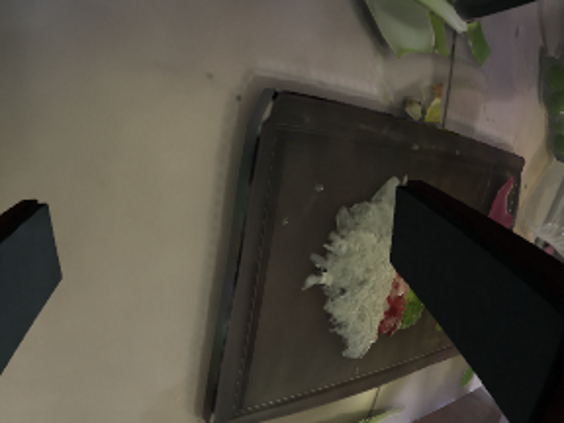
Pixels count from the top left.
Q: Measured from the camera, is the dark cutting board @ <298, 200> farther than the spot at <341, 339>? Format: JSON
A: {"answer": false}
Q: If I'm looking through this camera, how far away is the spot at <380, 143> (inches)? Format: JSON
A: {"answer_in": 11}
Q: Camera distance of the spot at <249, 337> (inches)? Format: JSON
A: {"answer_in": 10}
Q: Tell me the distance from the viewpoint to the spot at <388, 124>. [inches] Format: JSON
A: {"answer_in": 10}
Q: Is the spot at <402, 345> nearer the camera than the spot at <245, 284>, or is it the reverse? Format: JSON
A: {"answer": "spot at <245, 284>"}
